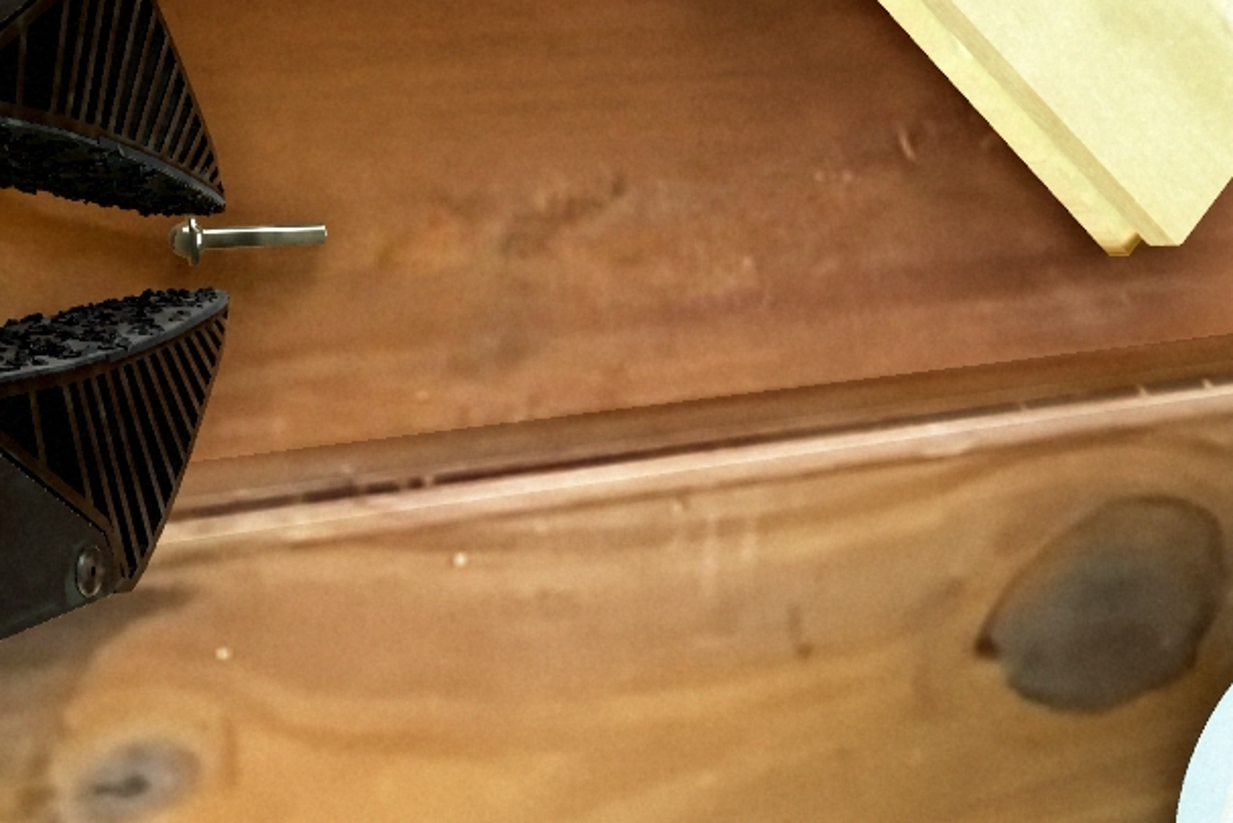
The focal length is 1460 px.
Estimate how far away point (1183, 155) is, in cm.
26.7
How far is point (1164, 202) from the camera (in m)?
0.266
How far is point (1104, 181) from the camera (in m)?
0.266
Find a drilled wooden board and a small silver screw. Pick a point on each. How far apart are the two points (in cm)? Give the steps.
Drilled wooden board: pixel (988, 90), depth ≈ 26.2 cm
Small silver screw: pixel (191, 238), depth ≈ 21.5 cm
Gap in the image plane ≈ 12.8 cm
Depth gap = 26.2 - 21.5 = 4.7 cm
Distance = sqrt(gap in the image plane^2 + depth gap^2) = sqrt(12.8^2 + 4.7^2) = 13.6 cm
